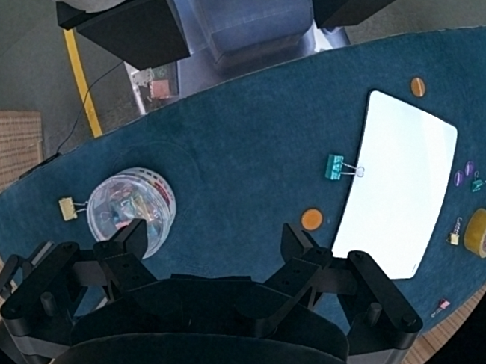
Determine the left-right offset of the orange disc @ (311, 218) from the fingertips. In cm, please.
Right by 13.1 cm.
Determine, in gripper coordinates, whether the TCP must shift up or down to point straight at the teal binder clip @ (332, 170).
Up.
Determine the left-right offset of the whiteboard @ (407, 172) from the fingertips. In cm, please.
Right by 30.0 cm.
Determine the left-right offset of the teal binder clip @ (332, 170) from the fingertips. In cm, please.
Right by 15.3 cm.
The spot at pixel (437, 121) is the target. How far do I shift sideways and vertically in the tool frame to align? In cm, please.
Right by 36.8 cm / up by 9.7 cm.
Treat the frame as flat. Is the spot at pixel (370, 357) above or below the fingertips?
Below.
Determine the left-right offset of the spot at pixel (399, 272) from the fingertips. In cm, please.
Right by 33.6 cm.
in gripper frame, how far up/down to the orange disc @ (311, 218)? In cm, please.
Down by 5.6 cm.
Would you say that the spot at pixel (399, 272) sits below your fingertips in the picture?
Yes.
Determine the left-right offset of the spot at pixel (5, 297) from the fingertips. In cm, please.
Left by 24.9 cm.
